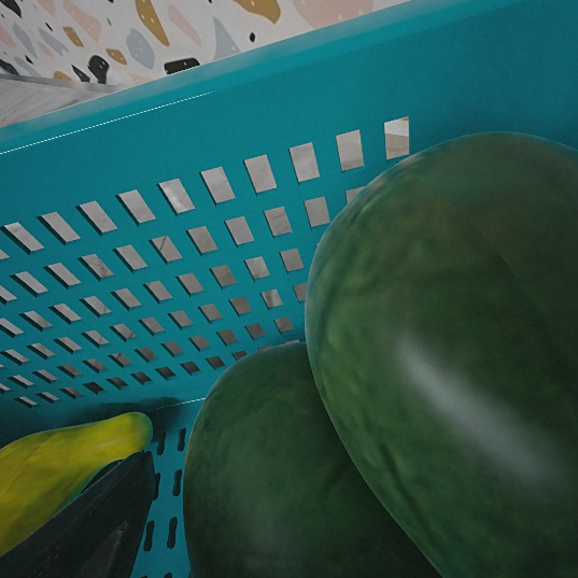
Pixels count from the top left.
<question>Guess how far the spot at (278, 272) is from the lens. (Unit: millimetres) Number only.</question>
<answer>96</answer>
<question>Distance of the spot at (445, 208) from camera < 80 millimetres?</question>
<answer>Yes.</answer>
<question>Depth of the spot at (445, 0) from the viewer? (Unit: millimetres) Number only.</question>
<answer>56</answer>
